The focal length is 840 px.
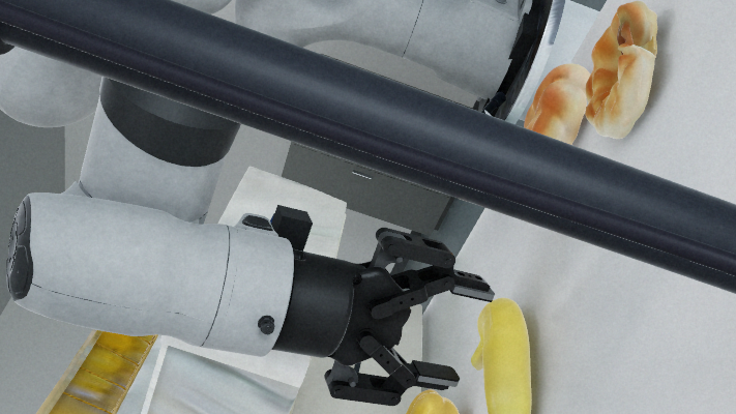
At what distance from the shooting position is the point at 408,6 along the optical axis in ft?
3.775

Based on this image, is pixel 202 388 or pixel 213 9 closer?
pixel 202 388

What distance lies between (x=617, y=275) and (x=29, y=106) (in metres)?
0.527

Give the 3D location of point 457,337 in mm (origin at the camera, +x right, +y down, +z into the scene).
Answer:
(103, 151, 965)

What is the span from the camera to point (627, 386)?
482mm

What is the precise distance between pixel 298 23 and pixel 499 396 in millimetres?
707

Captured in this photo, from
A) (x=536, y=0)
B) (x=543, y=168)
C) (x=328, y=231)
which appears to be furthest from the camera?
(x=536, y=0)

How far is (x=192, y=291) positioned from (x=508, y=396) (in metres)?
0.244

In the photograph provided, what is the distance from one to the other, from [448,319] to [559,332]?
42.1cm

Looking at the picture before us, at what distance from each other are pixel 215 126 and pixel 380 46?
631 mm

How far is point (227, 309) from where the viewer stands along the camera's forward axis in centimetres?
56.8

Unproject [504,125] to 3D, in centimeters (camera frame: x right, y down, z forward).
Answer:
(4.1, -2.4, 24.9)

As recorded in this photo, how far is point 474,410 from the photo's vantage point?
0.790m

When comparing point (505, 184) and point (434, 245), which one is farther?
point (434, 245)

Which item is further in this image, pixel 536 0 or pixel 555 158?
pixel 536 0

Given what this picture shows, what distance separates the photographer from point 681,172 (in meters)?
0.508

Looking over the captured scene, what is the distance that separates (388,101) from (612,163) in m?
0.071

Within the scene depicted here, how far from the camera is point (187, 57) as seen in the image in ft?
0.778

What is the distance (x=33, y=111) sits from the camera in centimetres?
77.4

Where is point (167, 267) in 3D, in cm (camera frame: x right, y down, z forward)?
(-12.9, 3.9, 55.5)

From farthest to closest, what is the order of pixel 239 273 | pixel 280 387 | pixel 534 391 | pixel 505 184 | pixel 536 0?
pixel 536 0 > pixel 280 387 > pixel 534 391 > pixel 239 273 > pixel 505 184

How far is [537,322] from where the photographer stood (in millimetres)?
690

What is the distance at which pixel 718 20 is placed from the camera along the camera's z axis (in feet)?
1.738
